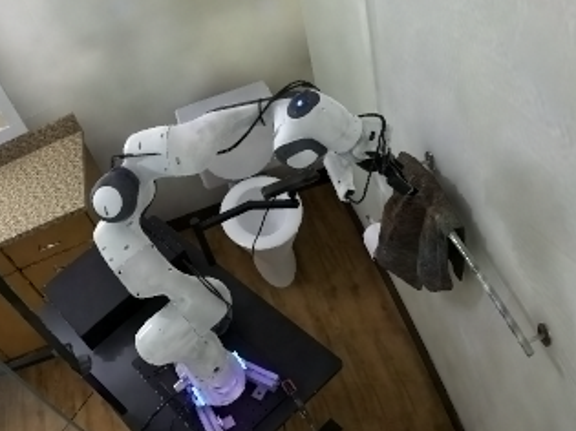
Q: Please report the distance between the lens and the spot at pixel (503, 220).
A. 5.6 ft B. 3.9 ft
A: B
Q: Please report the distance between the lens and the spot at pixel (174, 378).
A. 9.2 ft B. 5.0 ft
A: B
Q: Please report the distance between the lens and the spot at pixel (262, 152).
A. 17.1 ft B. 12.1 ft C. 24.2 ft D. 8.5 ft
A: D
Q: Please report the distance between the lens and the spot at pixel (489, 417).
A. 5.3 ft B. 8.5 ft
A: A
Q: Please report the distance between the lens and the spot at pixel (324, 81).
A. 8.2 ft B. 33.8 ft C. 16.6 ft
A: A
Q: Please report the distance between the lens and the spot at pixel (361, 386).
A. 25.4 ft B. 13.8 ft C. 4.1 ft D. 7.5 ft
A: D
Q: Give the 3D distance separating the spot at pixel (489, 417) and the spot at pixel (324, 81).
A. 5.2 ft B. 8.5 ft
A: A
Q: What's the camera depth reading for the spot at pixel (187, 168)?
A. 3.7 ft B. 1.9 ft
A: A
